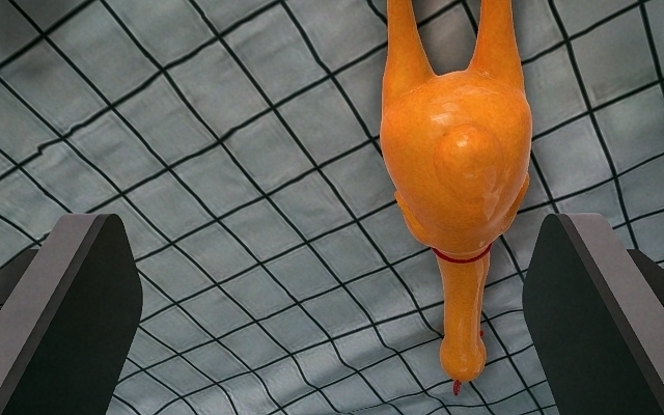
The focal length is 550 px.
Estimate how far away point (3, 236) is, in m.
0.359
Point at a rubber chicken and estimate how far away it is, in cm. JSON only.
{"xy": [451, 186], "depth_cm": 25.9}
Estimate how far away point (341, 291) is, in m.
0.399
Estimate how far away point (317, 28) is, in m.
0.280
